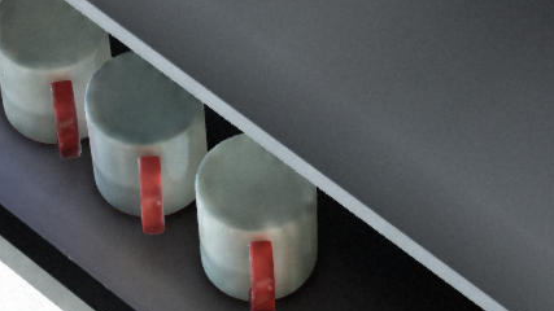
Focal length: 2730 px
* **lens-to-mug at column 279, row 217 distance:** 1.83 m
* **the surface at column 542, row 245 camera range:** 1.51 m
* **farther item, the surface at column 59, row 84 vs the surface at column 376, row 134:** the surface at column 59, row 84
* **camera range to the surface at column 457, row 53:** 1.59 m
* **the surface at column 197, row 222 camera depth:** 1.94 m
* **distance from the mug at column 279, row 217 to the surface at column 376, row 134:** 0.28 m
